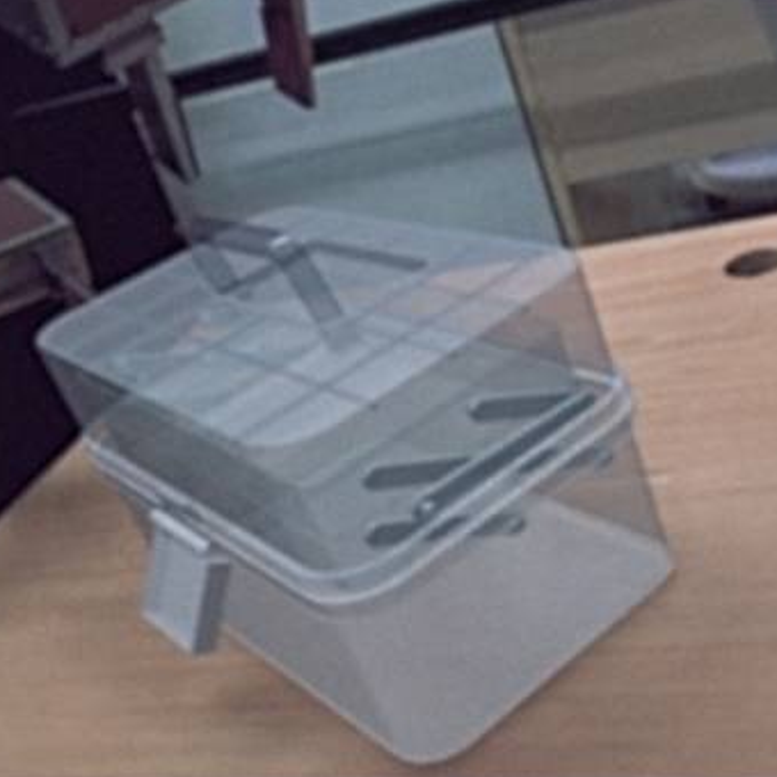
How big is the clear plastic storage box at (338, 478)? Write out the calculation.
Real size ≈ 26.1 cm
Edge pixels: (151, 549), (623, 372)
Size in pixels = sqrt((623 - 151)^2 + (549 - 372)^2) = 504 px
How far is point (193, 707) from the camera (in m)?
0.661
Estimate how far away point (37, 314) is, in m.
2.130
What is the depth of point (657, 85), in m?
1.927
